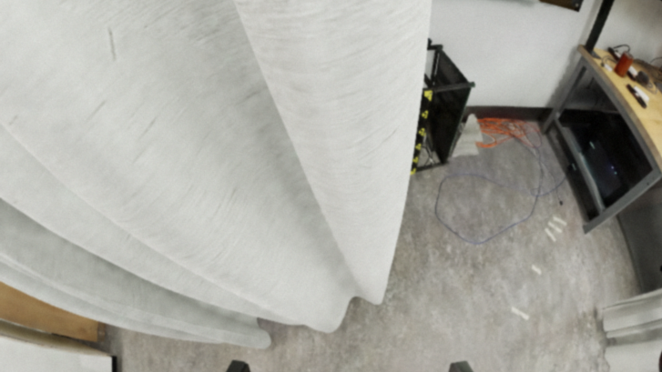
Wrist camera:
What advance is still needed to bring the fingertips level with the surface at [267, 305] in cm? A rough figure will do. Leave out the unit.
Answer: 35
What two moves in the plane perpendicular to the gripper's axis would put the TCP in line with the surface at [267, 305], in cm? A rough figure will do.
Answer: left 15 and down 16
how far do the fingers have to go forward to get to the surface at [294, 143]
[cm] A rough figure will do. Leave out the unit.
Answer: 6
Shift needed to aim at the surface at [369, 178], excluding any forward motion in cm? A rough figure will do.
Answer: right 1 and up 8
